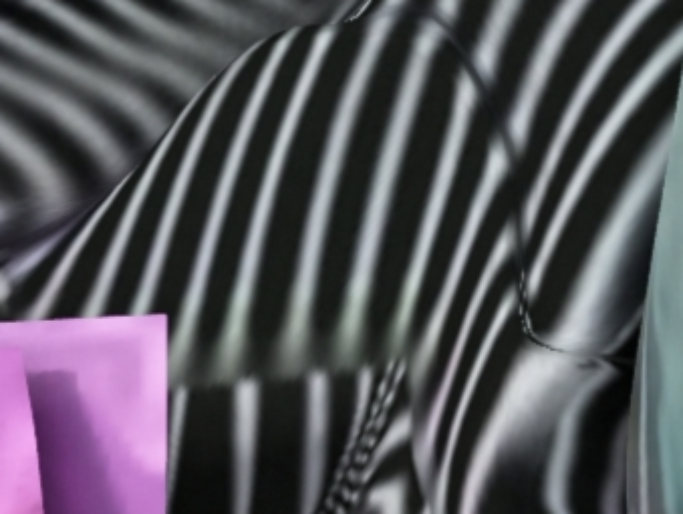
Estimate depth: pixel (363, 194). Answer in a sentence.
As far as I can tell, pixel (363, 194) is 21.0 centimeters from the camera.
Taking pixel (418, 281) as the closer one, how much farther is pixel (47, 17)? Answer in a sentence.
The depth of pixel (47, 17) minus the depth of pixel (418, 281) comes out to 4.4 centimeters.
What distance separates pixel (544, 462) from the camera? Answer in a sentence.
The camera is separated from pixel (544, 462) by 18.2 centimeters.
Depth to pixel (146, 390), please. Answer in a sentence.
Looking through the camera, pixel (146, 390) is about 17.7 centimeters away.
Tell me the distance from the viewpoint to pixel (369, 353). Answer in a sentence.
Pixel (369, 353) sits 20.7 centimeters from the camera.
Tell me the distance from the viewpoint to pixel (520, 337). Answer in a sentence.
The image puts pixel (520, 337) at a depth of 18.3 centimeters.
